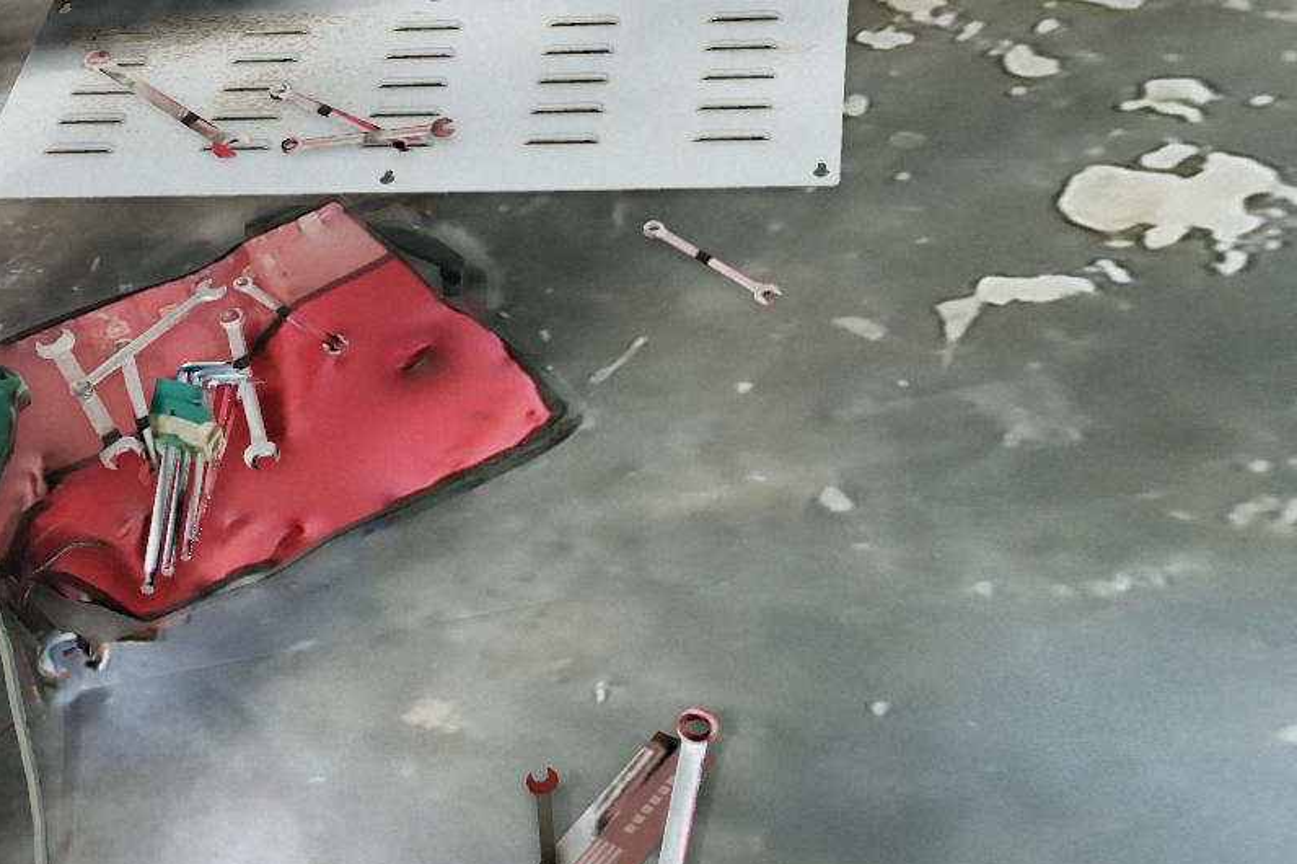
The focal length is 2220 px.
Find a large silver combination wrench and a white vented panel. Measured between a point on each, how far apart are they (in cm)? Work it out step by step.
Large silver combination wrench: at (681, 824), depth ≈ 125.0 cm
White vented panel: at (644, 82), depth ≈ 174.8 cm
Gap across the image ≈ 53.9 cm
Depth gap = 174.8 − 125.0 = 49.8 cm
Total distance = √(gap across the image² + depth gap²) = √(53.9² + 49.8²) = 73.4 cm
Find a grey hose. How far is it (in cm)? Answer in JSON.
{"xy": [15, 698], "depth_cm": 134.9}
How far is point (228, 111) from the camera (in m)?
1.788
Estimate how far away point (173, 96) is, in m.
1.817
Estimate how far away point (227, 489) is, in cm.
149.2
